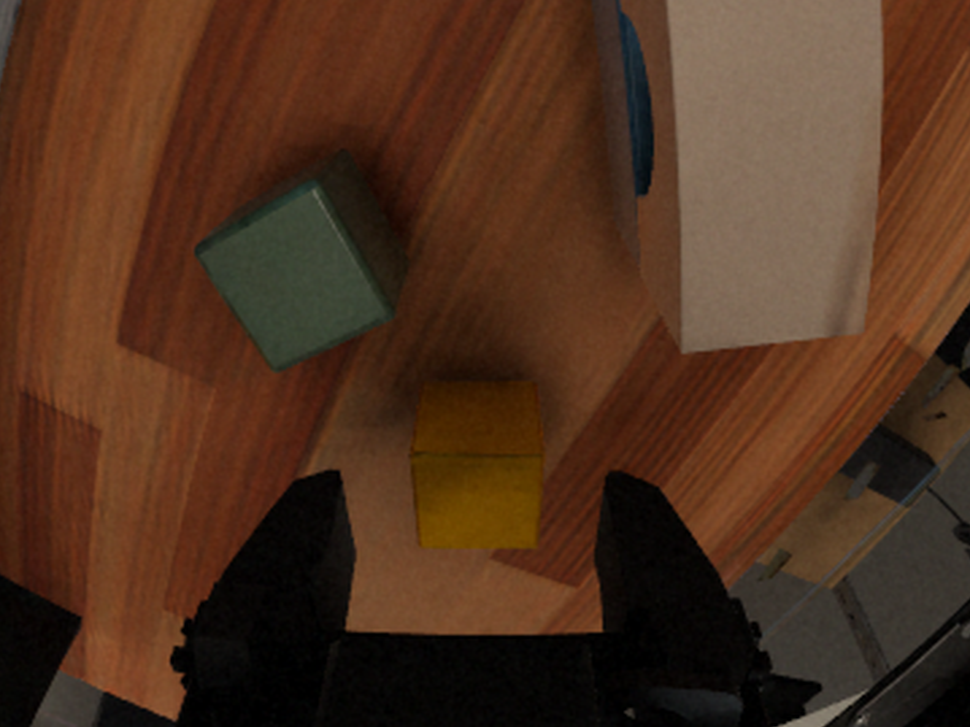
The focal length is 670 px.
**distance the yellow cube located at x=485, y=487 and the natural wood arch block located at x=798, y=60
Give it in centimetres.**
Just about 10.2 centimetres.

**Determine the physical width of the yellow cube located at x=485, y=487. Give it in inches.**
The yellow cube located at x=485, y=487: about 1.1 inches.

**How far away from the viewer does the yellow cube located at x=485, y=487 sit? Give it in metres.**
0.140 metres, roughly.

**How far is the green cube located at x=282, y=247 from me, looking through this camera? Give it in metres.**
About 0.113 metres.

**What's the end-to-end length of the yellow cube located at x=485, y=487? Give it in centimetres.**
Approximately 3.9 centimetres.

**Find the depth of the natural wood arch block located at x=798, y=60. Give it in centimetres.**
It's 6.9 centimetres away.

